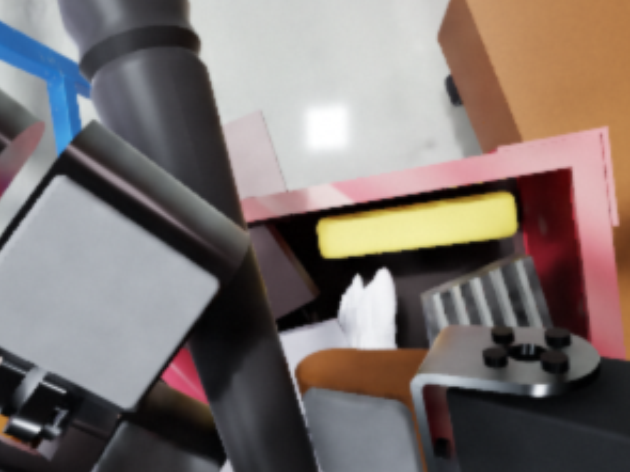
Who's farther from the camera here, the yellow bar at (441, 231) or point (543, 86)?

Point (543, 86) is the farther one.

whether point (127, 445) is farther from the viewer than point (95, 362)
(yes/no)

Yes.

Is distance camera to point (268, 406) smaller than 4 centimetres? (yes/no)

No.

How far is point (609, 334) from me, looking through this camera?

I'd say 14 centimetres.

The yellow bar at (441, 231) is how far from point (56, 116)?

76 centimetres

Along the viewing direction, how far away is point (56, 116)?

It's roughly 69 centimetres from the lens.

